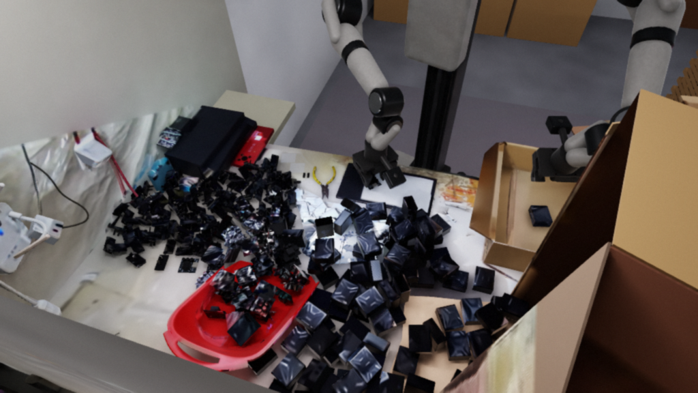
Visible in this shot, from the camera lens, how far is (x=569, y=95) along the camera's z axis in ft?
8.229

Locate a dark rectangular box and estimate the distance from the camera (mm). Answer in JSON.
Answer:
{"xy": [344, 217], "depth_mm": 997}

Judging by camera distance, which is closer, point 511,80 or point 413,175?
point 413,175

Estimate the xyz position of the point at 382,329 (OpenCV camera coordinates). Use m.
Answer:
(0.066, 0.265, 0.817)

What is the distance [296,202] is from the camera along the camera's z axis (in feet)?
3.511

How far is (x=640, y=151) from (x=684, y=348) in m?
0.190

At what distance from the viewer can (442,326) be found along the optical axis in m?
0.851

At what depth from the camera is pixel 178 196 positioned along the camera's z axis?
1.072 meters

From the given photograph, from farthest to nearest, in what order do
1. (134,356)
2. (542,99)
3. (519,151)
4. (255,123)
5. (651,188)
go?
(542,99), (255,123), (519,151), (651,188), (134,356)

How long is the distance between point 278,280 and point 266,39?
1.206 m

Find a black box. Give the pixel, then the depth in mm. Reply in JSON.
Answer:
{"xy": [204, 132], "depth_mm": 1176}

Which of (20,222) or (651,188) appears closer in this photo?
(651,188)

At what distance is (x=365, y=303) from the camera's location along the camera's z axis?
0.828 m

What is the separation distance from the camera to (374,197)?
1.093m

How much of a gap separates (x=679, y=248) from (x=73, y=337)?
475 millimetres

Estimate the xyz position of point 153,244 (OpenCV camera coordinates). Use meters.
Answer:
(-0.484, 0.119, 1.011)

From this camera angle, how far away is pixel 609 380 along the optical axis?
409 mm

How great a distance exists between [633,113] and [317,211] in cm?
72.2

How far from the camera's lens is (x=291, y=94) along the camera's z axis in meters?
2.139
